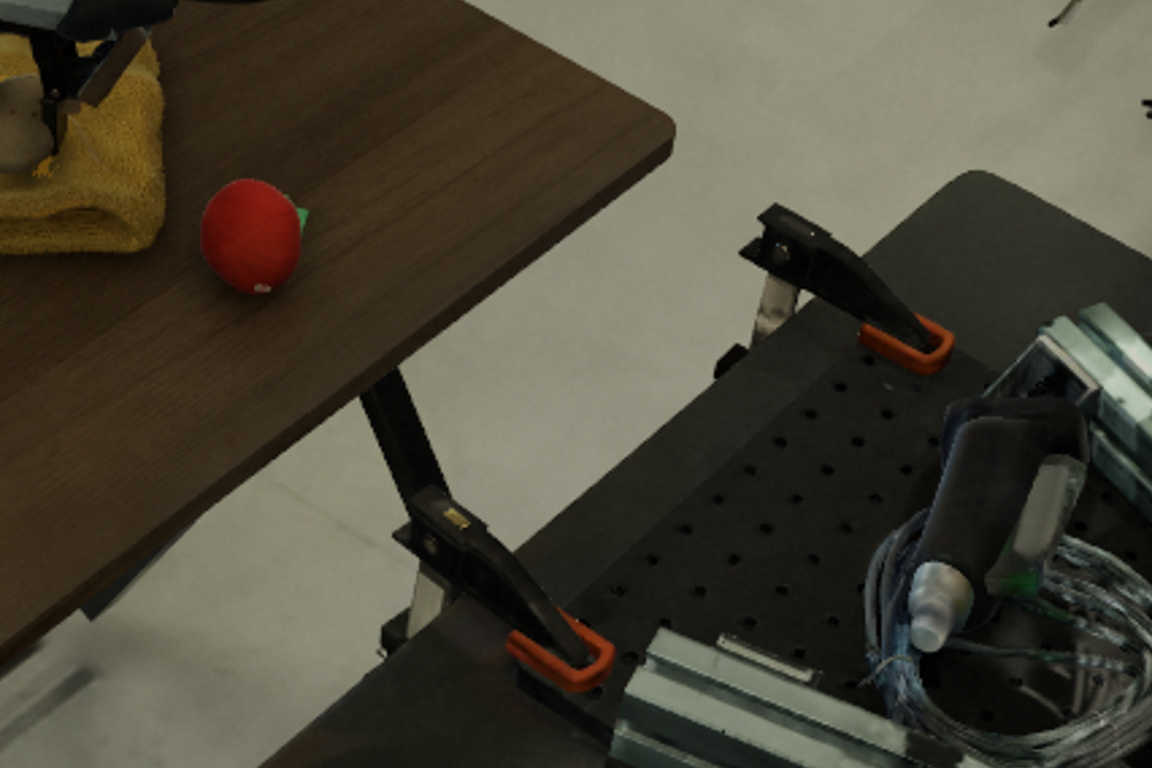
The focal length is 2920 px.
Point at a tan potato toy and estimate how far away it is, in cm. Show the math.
Position in the image: (14, 109)
Edges: (1, 81), (19, 172)
Size in pixels = √((19 − 1)² + (172 − 81)²) = 93 px
Physical size ≈ 4.8 cm
Depth = focal length × physical size ÷ size in pixels = 2920 × 4.8 ÷ 93 = 150.7 cm
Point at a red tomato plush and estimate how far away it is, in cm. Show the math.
Position in the image: (252, 214)
Edges: (202, 211), (298, 259)
Size in pixels = √((298 − 202)² + (259 − 211)²) = 107 px
Physical size ≈ 5.2 cm
Depth = focal length × physical size ÷ size in pixels = 2920 × 5.2 ÷ 107 = 141.9 cm
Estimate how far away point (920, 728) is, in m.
1.165
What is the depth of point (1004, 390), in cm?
131.2
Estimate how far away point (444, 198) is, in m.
1.512
